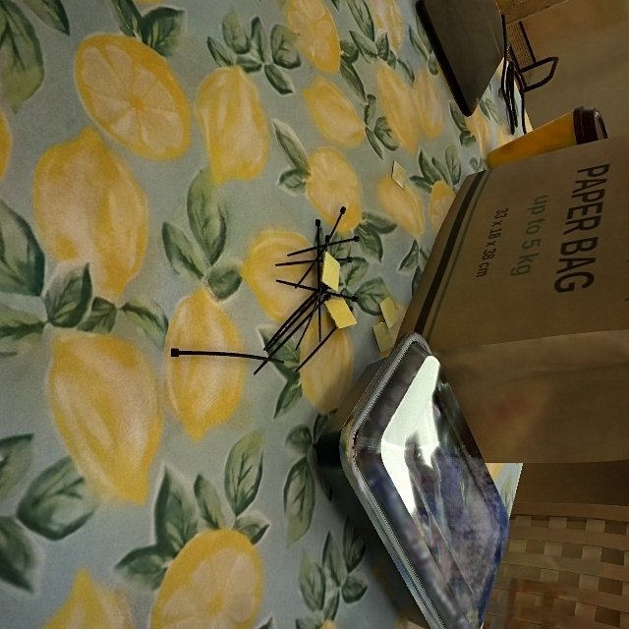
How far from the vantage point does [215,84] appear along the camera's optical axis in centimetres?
41.6

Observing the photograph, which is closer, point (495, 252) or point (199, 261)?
point (199, 261)

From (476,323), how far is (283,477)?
0.685 ft

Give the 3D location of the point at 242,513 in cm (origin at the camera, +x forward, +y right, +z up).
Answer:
(37.2, -4.4, -12.0)

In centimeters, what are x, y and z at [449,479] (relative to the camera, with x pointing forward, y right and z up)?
(46.4, 10.2, -12.4)

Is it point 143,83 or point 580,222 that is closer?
point 143,83

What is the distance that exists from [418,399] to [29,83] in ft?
1.017

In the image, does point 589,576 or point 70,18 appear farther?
point 589,576

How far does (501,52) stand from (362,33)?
380 mm

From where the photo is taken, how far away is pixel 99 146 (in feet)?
1.097

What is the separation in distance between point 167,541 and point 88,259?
0.154m

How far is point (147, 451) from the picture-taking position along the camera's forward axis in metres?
0.326

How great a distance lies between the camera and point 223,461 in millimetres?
365

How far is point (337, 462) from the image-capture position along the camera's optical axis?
1.344 feet

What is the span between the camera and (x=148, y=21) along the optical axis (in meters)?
0.378

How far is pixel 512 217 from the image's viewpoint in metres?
0.600

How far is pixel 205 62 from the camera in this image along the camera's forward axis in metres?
0.413
